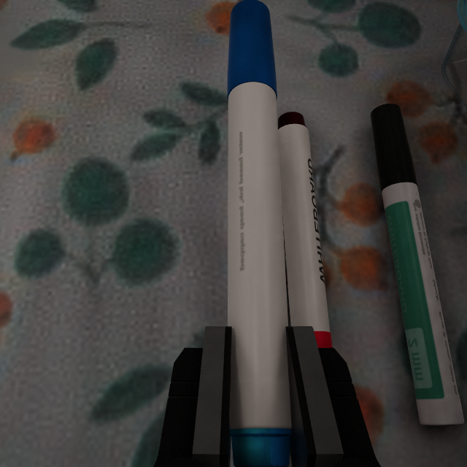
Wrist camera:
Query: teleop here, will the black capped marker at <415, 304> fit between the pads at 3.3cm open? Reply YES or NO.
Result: YES.
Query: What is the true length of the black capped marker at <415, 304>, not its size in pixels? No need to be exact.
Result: 10cm.
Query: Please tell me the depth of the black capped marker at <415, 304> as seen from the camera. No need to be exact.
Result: 19cm.
